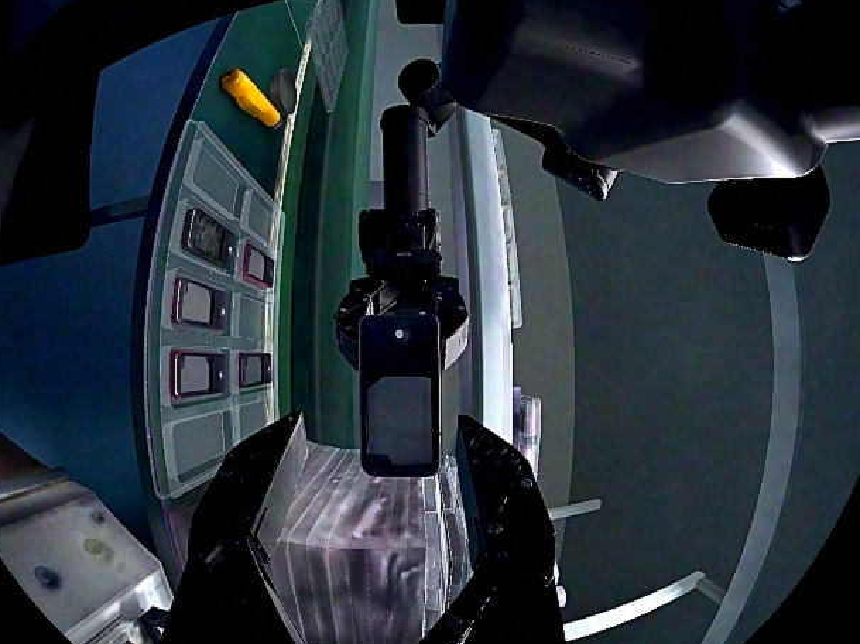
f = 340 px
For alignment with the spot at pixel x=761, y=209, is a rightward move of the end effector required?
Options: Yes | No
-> Yes
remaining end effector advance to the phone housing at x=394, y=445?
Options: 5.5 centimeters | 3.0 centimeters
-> 3.0 centimeters
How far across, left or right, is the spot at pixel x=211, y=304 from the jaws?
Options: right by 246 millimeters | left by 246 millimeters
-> left by 246 millimeters
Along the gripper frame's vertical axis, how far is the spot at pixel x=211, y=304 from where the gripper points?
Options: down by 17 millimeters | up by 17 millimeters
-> down by 17 millimeters
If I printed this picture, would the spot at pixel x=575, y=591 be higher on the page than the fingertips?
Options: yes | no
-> no
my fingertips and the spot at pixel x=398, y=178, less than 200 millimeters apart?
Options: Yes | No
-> No
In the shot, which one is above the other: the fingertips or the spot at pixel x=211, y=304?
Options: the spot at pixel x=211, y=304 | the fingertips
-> the spot at pixel x=211, y=304
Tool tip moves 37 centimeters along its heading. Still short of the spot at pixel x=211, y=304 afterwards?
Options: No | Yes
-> No
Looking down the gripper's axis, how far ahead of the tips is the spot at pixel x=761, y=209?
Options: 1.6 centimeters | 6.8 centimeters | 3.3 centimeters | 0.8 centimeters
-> 6.8 centimeters
